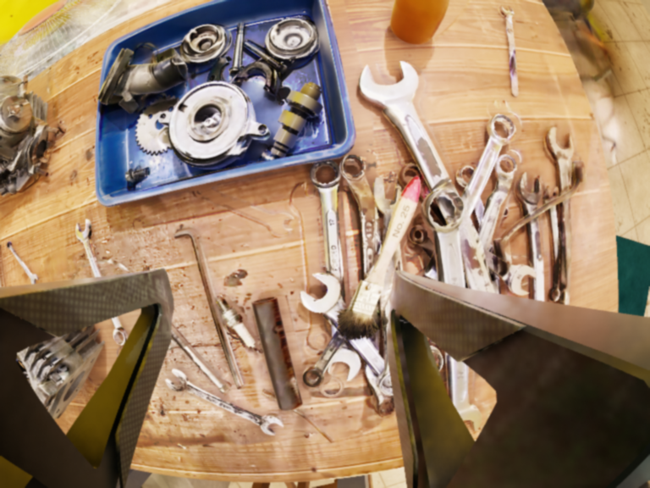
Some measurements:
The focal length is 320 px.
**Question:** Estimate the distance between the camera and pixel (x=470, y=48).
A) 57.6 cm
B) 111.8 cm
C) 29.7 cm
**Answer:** C) 29.7 cm

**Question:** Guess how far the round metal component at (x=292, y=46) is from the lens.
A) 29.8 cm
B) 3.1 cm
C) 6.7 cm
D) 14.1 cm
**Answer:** A) 29.8 cm

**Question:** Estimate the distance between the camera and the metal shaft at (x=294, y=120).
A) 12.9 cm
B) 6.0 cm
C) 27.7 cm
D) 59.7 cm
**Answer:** C) 27.7 cm

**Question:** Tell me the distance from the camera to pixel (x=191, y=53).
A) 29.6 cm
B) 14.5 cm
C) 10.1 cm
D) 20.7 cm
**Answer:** A) 29.6 cm

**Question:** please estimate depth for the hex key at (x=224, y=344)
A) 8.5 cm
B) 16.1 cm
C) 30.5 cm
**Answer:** C) 30.5 cm

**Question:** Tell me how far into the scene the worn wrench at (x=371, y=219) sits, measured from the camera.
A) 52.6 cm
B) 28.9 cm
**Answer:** B) 28.9 cm

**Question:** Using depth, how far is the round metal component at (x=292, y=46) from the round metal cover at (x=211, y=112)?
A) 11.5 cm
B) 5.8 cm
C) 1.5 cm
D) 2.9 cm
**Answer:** A) 11.5 cm

